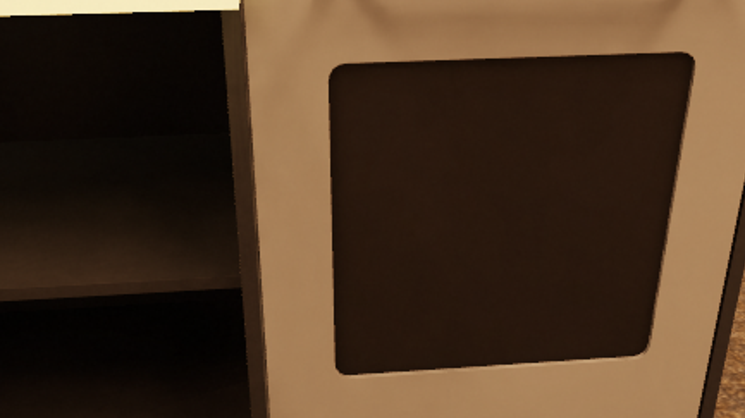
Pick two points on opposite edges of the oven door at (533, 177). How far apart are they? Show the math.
Physical size ≈ 29.0 cm
Edges: (255, 181), (744, 175)
Size in pixels = √((744 - 255)² + (181 - 175)²) = 489 px
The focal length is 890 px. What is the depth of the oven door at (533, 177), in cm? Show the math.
Distance = focal length × physical size / size in pixels = 890 × 29.0 / 489 = 52.8 cm
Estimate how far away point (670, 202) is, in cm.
53.6
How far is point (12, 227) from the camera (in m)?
0.603
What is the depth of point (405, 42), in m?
0.472
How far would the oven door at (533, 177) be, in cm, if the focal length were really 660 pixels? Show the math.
Distance = focal length × physical size / size in pixels = 660 × 29.0 / 489 = 39.1 cm
